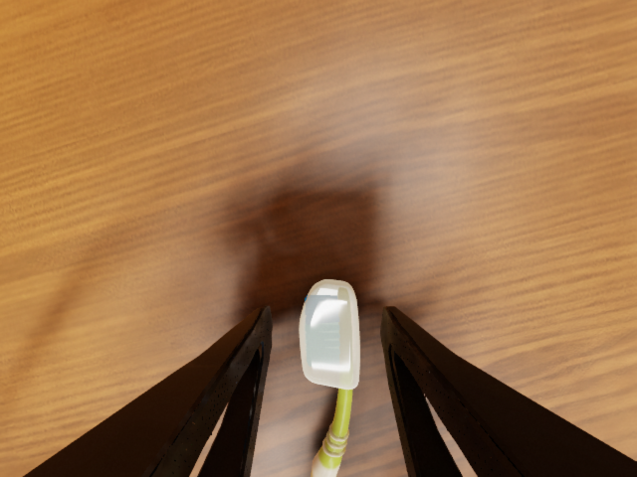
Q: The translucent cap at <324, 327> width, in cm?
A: I'd say 2.1 cm.
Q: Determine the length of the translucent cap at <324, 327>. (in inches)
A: Best guess, 1.5 in.
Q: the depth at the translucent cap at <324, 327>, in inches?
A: It's 3.3 in away.
